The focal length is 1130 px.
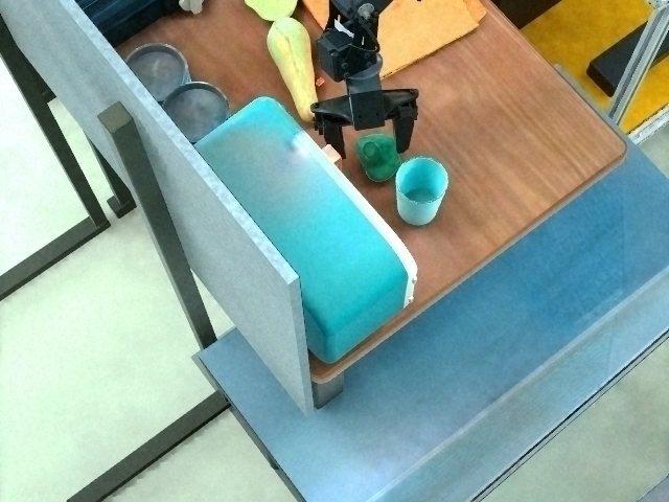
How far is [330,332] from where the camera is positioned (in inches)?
38.16

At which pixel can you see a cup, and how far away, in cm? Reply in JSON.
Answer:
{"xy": [419, 181], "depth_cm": 114.0}

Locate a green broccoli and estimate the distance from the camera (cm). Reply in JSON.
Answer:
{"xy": [381, 168], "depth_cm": 114.0}

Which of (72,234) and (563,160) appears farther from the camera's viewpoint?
(72,234)

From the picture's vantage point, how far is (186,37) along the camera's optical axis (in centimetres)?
122.5

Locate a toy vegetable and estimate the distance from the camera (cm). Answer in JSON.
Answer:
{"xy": [292, 35], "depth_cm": 117.8}

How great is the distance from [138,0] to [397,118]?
321 mm

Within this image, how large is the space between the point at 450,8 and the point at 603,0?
0.70 m

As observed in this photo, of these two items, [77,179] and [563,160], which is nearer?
[563,160]

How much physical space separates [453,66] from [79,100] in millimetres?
393

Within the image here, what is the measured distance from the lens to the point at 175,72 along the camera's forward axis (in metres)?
1.16

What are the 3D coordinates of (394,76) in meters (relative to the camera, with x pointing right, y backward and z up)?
(0.064, -1.206, 0.185)

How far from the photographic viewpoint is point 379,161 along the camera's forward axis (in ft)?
3.73

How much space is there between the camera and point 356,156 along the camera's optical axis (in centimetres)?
117.4

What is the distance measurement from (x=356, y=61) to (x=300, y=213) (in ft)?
0.48

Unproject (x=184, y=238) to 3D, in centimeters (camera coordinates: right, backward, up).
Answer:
(-15.1, -113.9, 1.2)

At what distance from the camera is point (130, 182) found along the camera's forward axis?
98.4 cm

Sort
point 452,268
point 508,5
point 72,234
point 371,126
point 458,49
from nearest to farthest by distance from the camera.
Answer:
point 371,126 → point 452,268 → point 458,49 → point 508,5 → point 72,234

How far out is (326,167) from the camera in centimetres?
99.9

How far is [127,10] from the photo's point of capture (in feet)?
3.90
